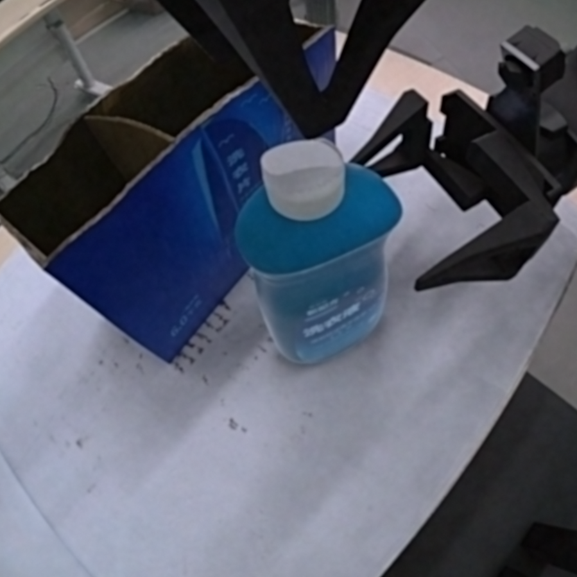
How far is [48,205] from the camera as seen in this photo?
0.250 metres

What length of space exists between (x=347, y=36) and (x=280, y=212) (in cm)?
8.2

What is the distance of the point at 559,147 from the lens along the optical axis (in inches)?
8.44

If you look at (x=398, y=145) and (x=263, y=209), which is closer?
(x=263, y=209)

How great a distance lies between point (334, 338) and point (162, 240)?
13.0cm

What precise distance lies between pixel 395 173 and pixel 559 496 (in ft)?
2.227

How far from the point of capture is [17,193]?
0.224 m

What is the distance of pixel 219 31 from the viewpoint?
0.125 meters

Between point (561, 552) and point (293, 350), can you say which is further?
point (561, 552)

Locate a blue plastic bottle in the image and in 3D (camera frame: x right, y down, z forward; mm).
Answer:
(307, 277), at (8, -5, 184)

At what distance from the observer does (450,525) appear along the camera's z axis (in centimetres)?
56.9

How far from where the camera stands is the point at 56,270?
185 millimetres

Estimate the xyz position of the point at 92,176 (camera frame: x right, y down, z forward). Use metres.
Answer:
(-0.146, -0.085, 0.272)

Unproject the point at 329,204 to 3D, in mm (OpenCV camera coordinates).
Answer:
(16, -33, 155)

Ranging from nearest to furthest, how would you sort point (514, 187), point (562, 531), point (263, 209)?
point (263, 209), point (514, 187), point (562, 531)

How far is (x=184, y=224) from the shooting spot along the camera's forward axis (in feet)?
0.813

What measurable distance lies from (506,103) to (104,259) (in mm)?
245

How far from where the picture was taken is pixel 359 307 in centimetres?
25.1
